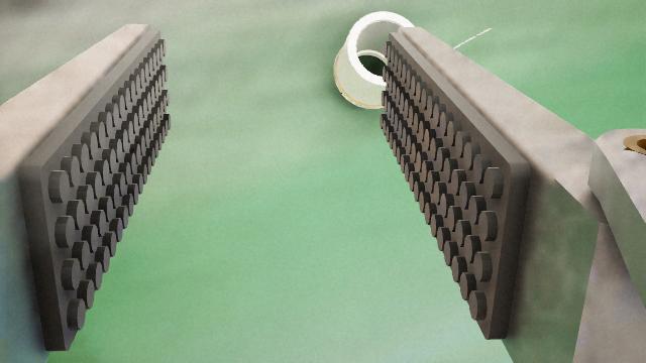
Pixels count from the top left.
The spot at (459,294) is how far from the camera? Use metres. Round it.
0.24 m
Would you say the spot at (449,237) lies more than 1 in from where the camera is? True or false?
true
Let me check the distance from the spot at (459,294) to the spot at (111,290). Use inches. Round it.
5 in
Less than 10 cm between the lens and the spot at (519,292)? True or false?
true
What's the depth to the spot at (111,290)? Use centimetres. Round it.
22 cm
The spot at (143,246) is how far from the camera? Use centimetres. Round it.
23 cm
